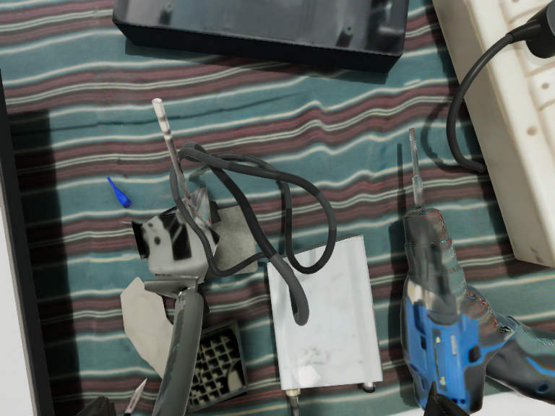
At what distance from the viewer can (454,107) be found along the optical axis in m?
0.224

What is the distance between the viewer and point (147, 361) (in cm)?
27.1

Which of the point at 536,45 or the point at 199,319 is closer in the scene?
the point at 199,319

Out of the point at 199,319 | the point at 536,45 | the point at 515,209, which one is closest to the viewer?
the point at 199,319

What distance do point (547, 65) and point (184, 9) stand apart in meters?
0.284

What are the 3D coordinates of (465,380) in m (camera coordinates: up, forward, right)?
(-0.124, 0.213, 0.135)

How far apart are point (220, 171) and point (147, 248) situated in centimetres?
10.4

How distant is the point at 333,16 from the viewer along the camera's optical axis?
9.51 inches

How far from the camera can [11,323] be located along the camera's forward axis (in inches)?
8.29

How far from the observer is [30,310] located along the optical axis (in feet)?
0.706

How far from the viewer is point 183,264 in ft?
0.711

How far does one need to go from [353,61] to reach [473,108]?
112mm

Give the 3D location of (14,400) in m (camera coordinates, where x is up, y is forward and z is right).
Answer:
(-0.138, 0.213, -0.188)

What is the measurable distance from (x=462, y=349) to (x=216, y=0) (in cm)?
33.2

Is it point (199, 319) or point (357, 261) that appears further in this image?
point (357, 261)

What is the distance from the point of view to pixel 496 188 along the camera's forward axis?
25.8 centimetres

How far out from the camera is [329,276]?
0.760 ft
